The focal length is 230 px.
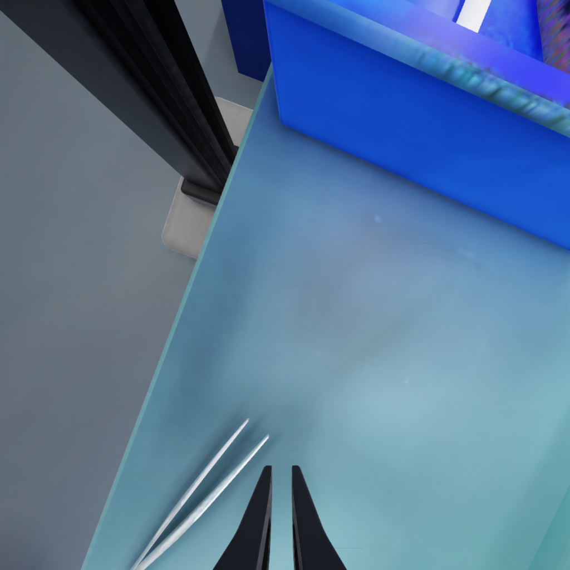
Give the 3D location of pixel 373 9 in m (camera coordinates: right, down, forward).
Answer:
(0.022, -0.067, 0.056)

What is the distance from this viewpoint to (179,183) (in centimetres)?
67.3

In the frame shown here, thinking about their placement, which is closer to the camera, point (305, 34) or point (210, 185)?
point (305, 34)

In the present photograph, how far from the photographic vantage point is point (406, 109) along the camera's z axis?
0.273 feet

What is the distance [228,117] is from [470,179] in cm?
73.7

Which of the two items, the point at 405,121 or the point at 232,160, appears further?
the point at 232,160

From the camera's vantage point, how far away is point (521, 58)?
0.056m

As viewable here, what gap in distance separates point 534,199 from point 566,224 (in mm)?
25

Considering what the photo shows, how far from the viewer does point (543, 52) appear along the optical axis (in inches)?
4.37

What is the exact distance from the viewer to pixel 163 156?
17.18 inches

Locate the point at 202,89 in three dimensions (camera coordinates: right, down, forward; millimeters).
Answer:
(-119, -281, 326)

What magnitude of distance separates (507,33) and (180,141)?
0.364m

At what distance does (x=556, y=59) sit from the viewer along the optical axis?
4.16 inches

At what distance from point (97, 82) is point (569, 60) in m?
0.394

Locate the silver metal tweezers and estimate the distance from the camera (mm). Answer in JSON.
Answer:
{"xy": [161, 549], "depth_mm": 132}

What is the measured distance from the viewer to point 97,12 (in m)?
0.173

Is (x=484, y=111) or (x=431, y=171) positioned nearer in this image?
(x=484, y=111)

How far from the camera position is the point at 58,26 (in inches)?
7.49
